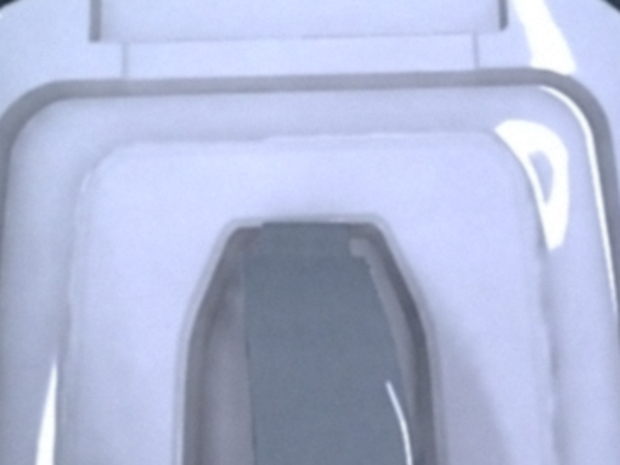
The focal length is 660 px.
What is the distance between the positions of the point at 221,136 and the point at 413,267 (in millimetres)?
52

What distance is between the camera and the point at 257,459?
0.099m

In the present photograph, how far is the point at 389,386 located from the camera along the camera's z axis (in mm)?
103

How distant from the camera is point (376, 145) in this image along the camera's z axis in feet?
0.469

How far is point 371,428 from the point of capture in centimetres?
10.0

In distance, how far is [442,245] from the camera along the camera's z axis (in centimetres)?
13.7

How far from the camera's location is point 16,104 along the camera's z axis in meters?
0.153

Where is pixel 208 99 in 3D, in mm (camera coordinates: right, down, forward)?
(-22, -30, 154)

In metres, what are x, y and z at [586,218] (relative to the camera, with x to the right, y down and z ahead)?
(0.062, -0.003, 0.140)

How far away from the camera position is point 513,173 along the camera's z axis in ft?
0.455

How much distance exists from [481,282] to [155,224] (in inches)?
2.76

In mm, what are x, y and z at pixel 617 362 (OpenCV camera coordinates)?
(66, 28, 133)

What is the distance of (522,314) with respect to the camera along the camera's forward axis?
0.133 metres

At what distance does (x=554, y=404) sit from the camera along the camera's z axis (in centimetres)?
13.0

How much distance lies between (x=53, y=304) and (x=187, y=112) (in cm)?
5.1
